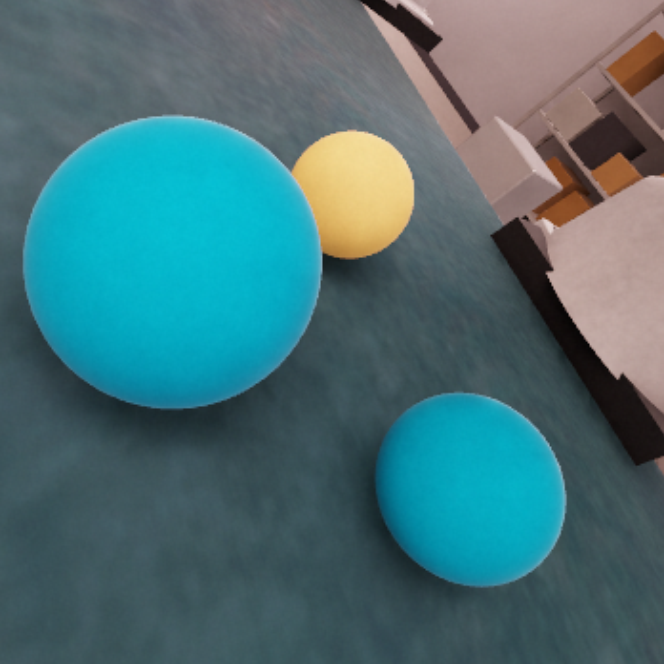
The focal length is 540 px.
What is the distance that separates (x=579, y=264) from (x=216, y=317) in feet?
1.10

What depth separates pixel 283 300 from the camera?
0.324 feet

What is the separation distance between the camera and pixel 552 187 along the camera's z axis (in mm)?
651

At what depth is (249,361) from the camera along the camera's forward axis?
101 mm

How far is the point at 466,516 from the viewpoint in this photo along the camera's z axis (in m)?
0.14

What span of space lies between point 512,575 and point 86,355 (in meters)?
0.12

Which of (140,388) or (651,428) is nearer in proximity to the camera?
(140,388)

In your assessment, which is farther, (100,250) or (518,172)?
(518,172)

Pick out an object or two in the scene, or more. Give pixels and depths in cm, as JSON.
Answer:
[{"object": "small blue ball", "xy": [477, 514], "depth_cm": 13.8}, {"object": "yellow ball", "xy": [371, 197], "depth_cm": 18.9}, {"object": "large blue ball", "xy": [182, 311], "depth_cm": 8.8}]

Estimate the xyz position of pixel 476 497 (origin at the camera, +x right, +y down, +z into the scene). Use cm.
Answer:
(3.4, 3.9, 13.8)

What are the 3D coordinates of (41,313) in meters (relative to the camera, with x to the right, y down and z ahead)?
(-0.053, -0.003, 0.095)

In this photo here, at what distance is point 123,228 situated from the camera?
0.09m

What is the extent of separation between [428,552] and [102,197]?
0.12 meters

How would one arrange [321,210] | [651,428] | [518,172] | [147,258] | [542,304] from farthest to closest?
[518,172] → [542,304] → [651,428] → [321,210] → [147,258]

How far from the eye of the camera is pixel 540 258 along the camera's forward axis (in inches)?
15.00

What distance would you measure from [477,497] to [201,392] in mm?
75

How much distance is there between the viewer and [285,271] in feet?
0.32

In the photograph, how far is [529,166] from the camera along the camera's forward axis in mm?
602
